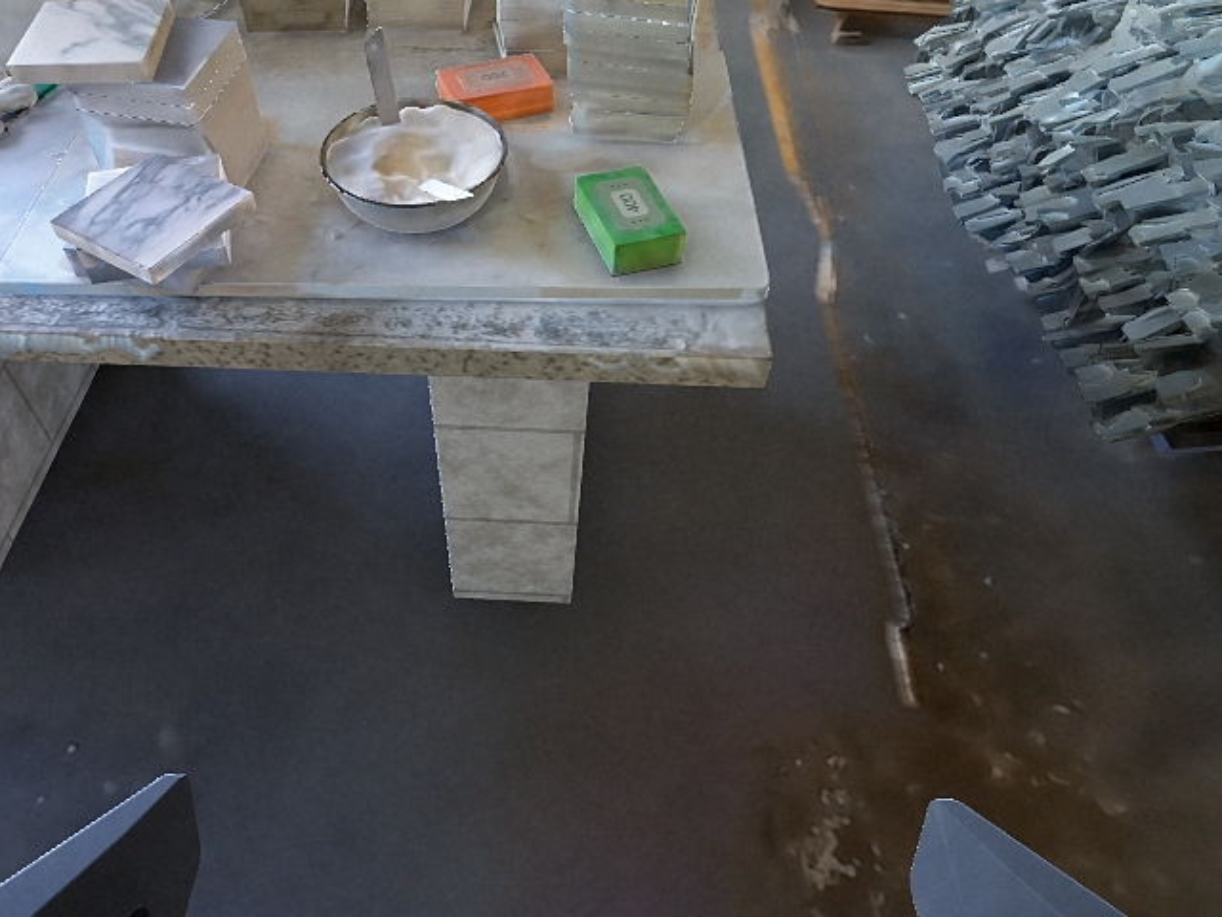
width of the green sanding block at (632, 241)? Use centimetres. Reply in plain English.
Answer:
To grasp the green sanding block at (632, 241), the gripper must open about 6.3 cm.
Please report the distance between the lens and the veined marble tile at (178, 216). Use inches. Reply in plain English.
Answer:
The veined marble tile at (178, 216) has a depth from the camera of 24.9 in.
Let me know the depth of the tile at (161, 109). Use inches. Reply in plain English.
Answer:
Seen from the camera, the tile at (161, 109) lies at a depth of 26.8 in.
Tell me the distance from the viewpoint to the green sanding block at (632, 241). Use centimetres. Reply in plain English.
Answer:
Relative to the camera, the green sanding block at (632, 241) sits at a depth of 67.3 cm.
